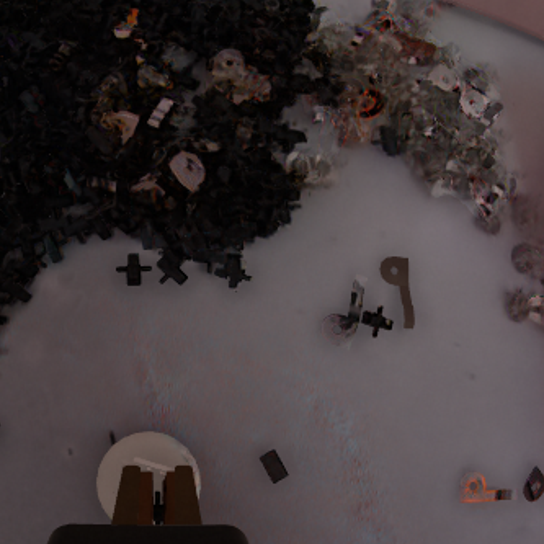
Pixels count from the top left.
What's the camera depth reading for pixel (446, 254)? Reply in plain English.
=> Roughly 19.8 cm from the viewpoint.
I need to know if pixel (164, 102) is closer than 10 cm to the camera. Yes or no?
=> no
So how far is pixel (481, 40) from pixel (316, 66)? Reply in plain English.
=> About 8.9 cm, straight-line.
